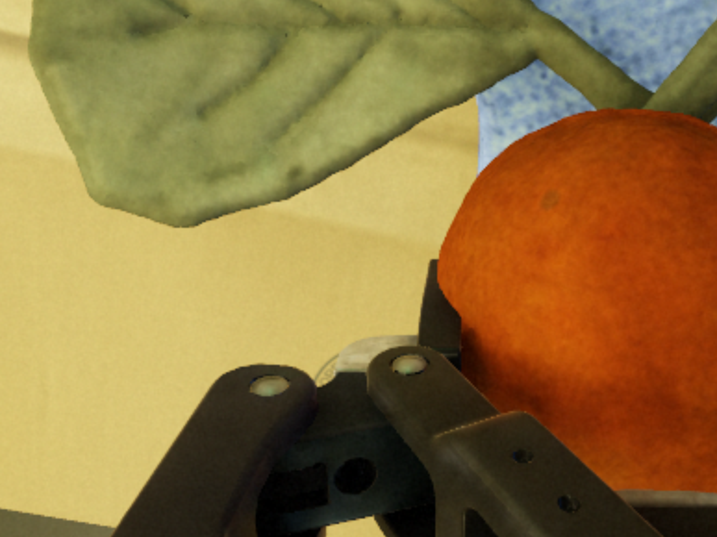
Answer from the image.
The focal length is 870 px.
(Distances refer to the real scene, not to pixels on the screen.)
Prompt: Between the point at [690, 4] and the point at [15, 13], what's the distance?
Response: 18.1 centimetres

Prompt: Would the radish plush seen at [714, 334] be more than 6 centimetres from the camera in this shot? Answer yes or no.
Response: yes

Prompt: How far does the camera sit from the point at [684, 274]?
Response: 11.9 centimetres

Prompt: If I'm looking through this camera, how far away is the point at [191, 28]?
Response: 15.8 centimetres

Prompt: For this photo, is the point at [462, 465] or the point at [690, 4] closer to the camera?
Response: the point at [462, 465]

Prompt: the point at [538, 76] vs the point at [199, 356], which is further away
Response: the point at [199, 356]

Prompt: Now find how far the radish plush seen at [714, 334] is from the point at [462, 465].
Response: 4.6 centimetres

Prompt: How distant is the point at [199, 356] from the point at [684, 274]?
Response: 20.8 centimetres

